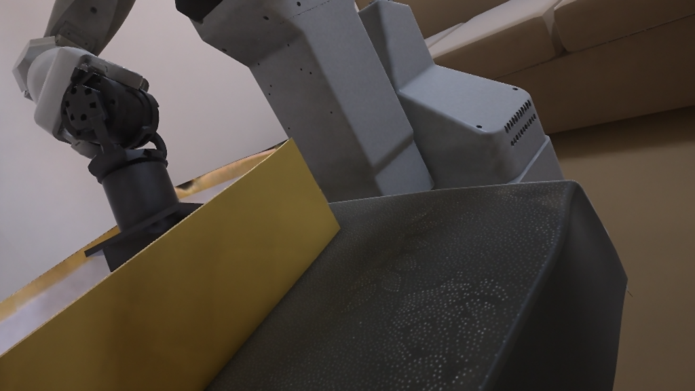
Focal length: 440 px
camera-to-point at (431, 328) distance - 273 mm
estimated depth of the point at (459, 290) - 291 mm
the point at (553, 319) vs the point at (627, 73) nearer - the point at (553, 319)
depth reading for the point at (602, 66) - 1237 mm
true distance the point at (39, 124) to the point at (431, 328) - 448 mm
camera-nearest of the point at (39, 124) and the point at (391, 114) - the point at (39, 124)
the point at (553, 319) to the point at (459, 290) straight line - 58 mm
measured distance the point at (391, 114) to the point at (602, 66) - 760 mm
